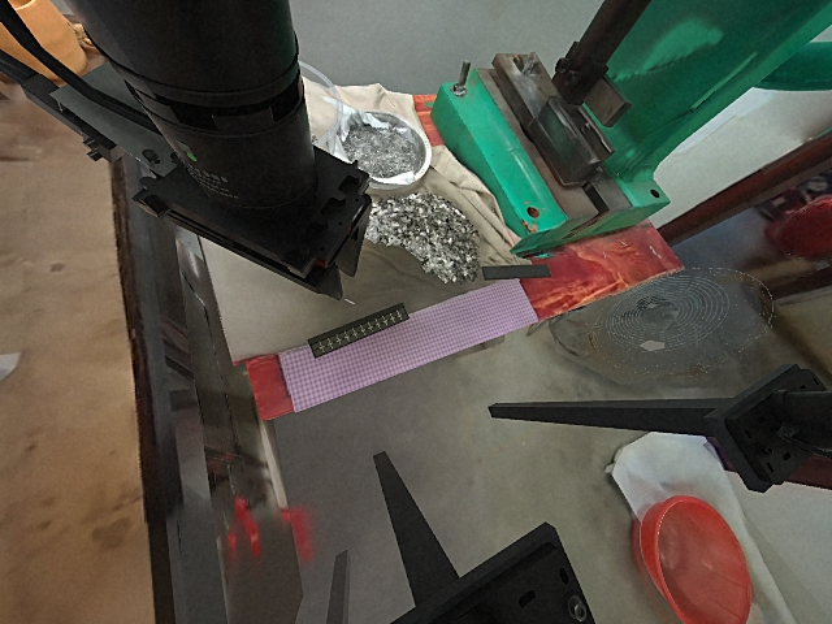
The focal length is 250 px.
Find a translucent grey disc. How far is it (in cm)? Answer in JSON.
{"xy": [642, 334], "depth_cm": 80.8}
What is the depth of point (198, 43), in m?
0.06
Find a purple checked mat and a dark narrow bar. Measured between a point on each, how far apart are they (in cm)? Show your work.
Purple checked mat: pixel (399, 355), depth ~ 23.6 cm
Dark narrow bar: pixel (359, 330), depth ~ 22.9 cm
Gap across the image ~ 4.4 cm
Depth gap = 23.6 - 22.9 = 0.7 cm
Straight-line distance = sqrt(gap across the image**2 + depth gap**2) = sqrt(4.4**2 + 0.7**2) = 4.5 cm
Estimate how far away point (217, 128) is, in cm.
8.5
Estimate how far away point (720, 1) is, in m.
0.23
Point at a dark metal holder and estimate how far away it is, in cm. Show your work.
Position in the image: (564, 138)
Edge pixels: (544, 105), (597, 177)
Apparent size = sqrt((597 - 544)**2 + (177 - 105)**2) = 89 px
Physical size ~ 10.4 cm
Distance = focal length * physical size / apparent size = 250 * 10.4 / 89 = 29.2 cm
